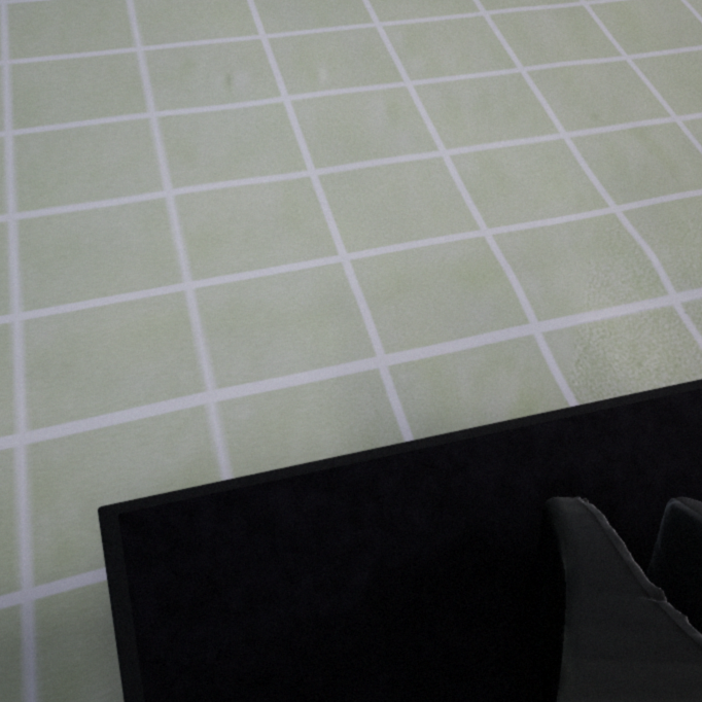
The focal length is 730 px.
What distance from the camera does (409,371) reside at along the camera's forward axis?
202 mm

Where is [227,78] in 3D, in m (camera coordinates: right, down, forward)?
(-0.045, -0.100, 0.268)

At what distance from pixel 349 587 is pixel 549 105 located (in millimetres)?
215

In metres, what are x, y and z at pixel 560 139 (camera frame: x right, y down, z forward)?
(0.076, -0.077, 0.262)

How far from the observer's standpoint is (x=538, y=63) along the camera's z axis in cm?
28.6

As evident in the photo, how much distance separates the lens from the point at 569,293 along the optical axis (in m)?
0.220

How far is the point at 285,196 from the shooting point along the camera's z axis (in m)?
0.237

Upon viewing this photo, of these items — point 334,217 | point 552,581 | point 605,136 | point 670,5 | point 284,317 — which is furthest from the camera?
point 670,5

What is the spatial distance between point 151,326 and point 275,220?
0.053 metres

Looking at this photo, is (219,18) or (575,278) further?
(219,18)

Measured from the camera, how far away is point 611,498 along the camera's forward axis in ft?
0.420

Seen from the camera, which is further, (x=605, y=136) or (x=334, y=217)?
(x=605, y=136)

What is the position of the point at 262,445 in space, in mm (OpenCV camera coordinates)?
(-22, 24, 186)

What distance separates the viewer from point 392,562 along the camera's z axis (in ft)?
0.393

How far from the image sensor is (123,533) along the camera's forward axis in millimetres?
115

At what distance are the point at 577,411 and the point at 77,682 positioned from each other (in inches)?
4.57

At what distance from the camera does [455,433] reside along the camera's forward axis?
127 millimetres

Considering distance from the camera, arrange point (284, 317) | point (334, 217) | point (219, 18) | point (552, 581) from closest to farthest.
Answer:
point (552, 581), point (284, 317), point (334, 217), point (219, 18)

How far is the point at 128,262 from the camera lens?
8.54 inches

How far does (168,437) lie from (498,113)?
6.69 inches

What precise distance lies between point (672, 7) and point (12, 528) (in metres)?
0.326

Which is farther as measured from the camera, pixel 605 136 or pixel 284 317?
pixel 605 136

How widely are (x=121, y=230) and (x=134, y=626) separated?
0.465 feet
